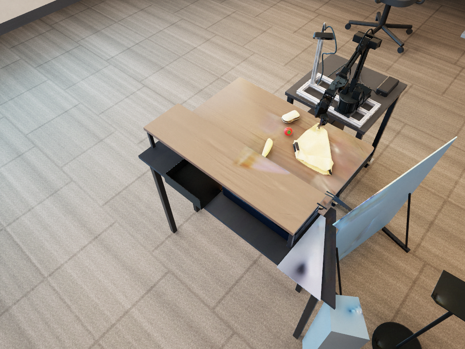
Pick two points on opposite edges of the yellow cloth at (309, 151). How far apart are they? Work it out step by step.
True size ≈ 16.2 cm
Opposite edges: (295, 154), (330, 147)
Size in the image = √((330 - 295)² + (154 - 147)²) = 36 px
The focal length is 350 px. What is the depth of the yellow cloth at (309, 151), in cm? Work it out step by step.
Distance from the camera = focal length × true size / size in the image = 350 × 16.2 / 36 = 157.5 cm
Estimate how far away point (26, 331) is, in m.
1.809
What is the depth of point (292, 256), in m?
1.269
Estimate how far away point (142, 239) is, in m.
2.122
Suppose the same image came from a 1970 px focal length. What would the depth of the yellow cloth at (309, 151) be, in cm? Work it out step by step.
Distance from the camera = focal length × true size / size in the image = 1970 × 16.2 / 36 = 886.5 cm
